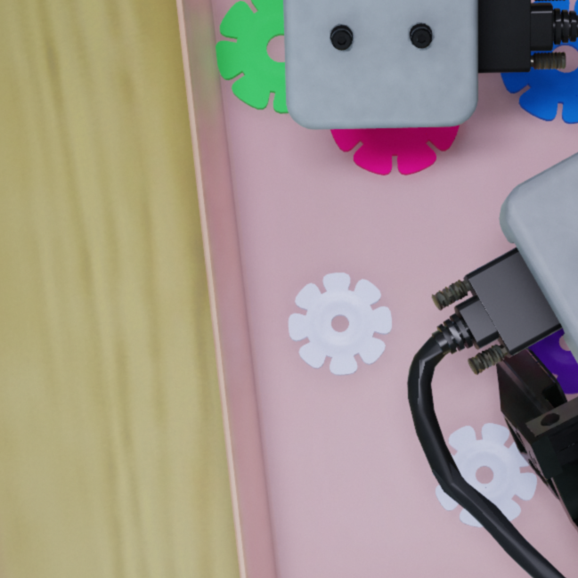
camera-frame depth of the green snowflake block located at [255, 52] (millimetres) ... 714
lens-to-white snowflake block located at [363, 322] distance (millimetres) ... 697
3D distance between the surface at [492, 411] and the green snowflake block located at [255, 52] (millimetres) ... 136
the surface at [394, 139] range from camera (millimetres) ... 708
